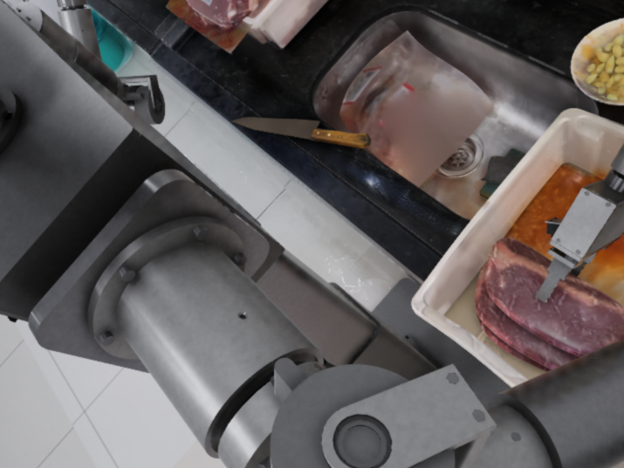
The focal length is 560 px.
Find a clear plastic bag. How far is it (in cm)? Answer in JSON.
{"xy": [425, 119], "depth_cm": 122.6}
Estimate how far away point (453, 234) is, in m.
0.966
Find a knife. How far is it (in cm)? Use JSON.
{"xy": [291, 126], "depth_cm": 117.9}
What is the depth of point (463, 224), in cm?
96.5
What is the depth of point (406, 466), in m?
0.272
